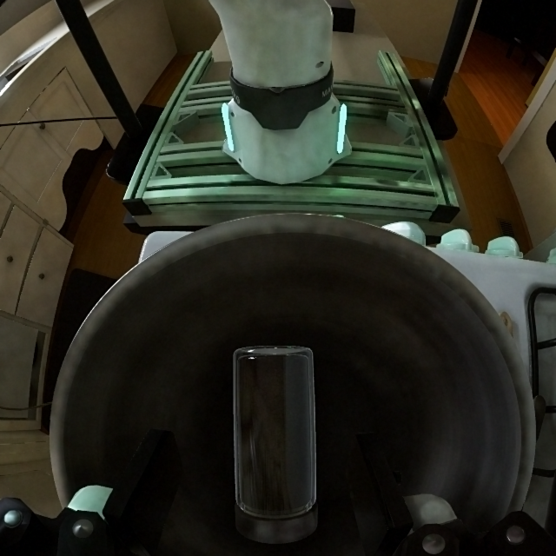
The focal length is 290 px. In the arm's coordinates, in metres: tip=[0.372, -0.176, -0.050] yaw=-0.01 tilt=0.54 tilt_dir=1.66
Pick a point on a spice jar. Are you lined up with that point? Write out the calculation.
Spice jar: pixel (259, 434)
Where the gripper would land: (271, 432)
Offset right in the image: about -0.005 m
Offset up in the image: about -0.002 m
Image right, in the arm's axes = (cos(yaw), sin(yaw)) = (cos(-0.01), sin(-0.01)) = (1.000, -0.010)
Image up, in the arm's axes = (-sin(yaw), cos(yaw)) = (0.010, 1.000)
Move = offset right * image right + offset up * image up = -0.005 * (1.000, -0.010) + (-0.002) * (0.010, 1.000) = (-0.005, -0.002) m
New position = tip + move = (0.372, -0.176) + (-0.005, -0.002) = (0.367, -0.178) m
Length of the move = sqrt((-0.005)^2 + (-0.002)^2) = 0.005 m
Lined up (within 0.02 m)? 0.005 < 0.02, so yes
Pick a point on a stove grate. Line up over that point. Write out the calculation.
Stove grate: pixel (534, 351)
Where the gripper would land: (271, 432)
Offset right in the image: about 0.225 m
Offset up in the image: about 0.023 m
Image right, in the arm's axes = (cos(yaw), sin(yaw)) = (cos(-0.01), sin(-0.01)) = (1.000, -0.010)
Image up, in the arm's axes = (-sin(yaw), cos(yaw)) = (0.010, 1.000)
Move = offset right * image right + offset up * image up = 0.225 * (1.000, -0.010) + 0.023 * (0.010, 1.000) = (0.225, 0.021) m
New position = tip + move = (0.372, -0.176) + (0.225, 0.021) = (0.597, -0.155) m
Length of the move = sqrt(0.225^2 + 0.021^2) = 0.226 m
Lined up before moving (within 0.02 m)? 0.226 >= 0.02, so no
